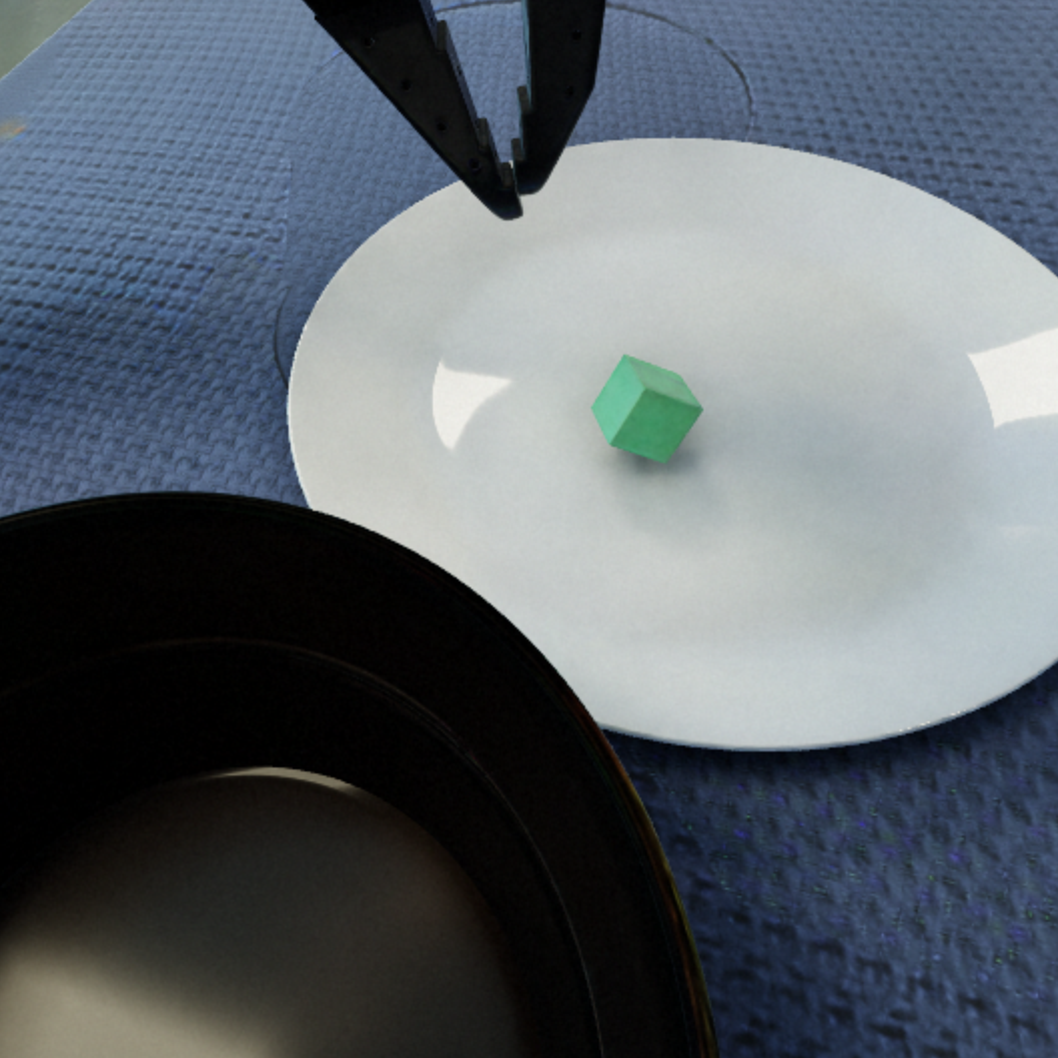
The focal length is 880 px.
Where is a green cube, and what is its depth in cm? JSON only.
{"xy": [634, 397], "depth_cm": 24.1}
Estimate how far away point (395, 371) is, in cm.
29.2
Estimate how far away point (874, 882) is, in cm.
18.6
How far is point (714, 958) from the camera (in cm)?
17.9
